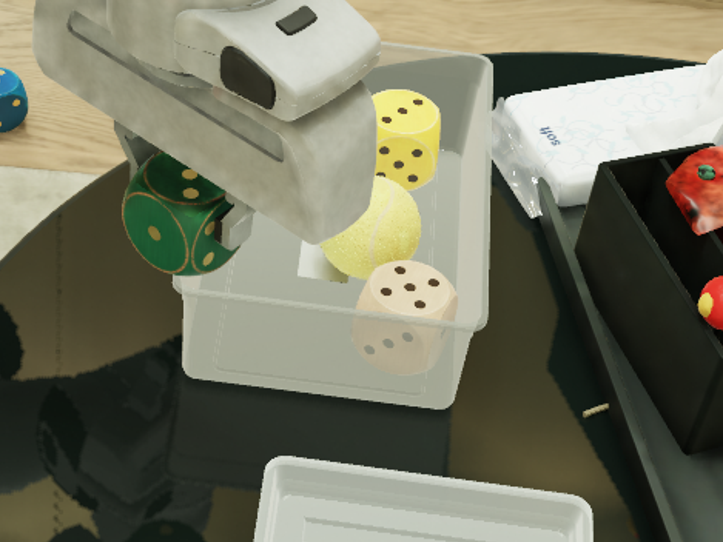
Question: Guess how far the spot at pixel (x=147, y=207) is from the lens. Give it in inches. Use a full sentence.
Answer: By my estimate, the spot at pixel (x=147, y=207) is 36.8 inches from the camera.

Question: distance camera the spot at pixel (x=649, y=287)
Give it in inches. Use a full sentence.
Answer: The range from the camera to the spot at pixel (x=649, y=287) is 42.7 inches.

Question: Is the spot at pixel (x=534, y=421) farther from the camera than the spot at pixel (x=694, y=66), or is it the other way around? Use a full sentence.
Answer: As for the spot at pixel (x=534, y=421) and the spot at pixel (x=694, y=66), the farther away is the spot at pixel (x=694, y=66).

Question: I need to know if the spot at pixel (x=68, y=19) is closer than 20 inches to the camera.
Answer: No.

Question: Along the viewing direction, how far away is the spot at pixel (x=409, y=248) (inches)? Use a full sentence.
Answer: By my estimate, the spot at pixel (x=409, y=248) is 44.4 inches from the camera.

